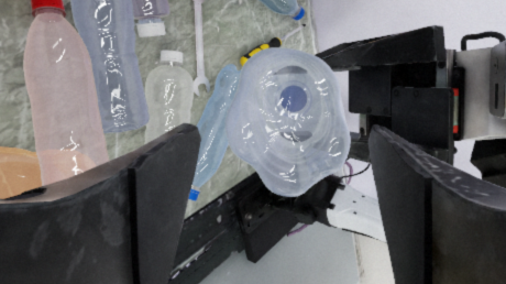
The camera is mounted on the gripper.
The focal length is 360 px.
Measured against the claw, the point at x=419, y=42 lies right.
To line up with the point at x=7, y=75, the gripper must shift left.
The remaining forward travel before the fingers are even with the point at x=7, y=75 is 18.1 cm.
